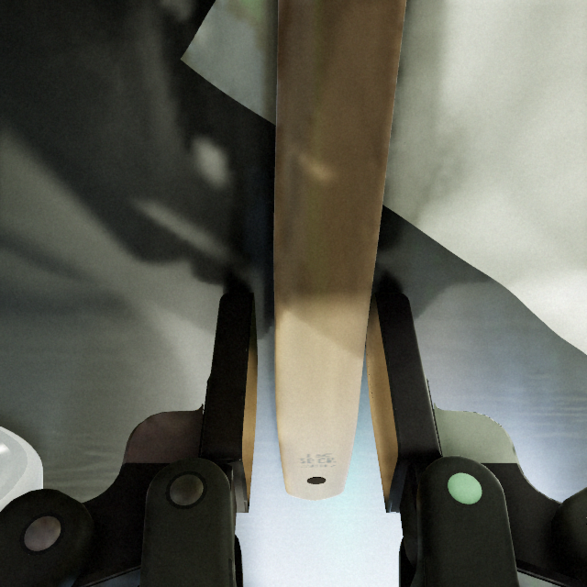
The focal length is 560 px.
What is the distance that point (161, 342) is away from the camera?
0.128m

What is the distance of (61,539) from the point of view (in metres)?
0.074

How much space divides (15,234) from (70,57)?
0.039 metres

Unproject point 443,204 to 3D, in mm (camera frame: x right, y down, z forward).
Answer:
(25, -15, 93)

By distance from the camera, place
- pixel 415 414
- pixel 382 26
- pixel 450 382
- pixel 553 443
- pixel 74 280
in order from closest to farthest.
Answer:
pixel 382 26
pixel 415 414
pixel 74 280
pixel 450 382
pixel 553 443

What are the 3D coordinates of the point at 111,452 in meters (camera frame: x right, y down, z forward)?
(-0.058, 0.050, 0.176)

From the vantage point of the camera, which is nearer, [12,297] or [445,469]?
[445,469]

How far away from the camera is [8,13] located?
0.070m

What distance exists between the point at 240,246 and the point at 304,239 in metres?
0.016

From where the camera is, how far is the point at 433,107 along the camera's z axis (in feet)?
0.259

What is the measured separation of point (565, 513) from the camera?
0.076 meters

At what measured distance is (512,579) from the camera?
7.0cm

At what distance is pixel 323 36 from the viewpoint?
6.5 centimetres

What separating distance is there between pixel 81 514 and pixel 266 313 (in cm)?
5.6

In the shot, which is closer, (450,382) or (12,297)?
(12,297)

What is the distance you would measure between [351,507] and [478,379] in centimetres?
10.2

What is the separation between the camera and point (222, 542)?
73mm
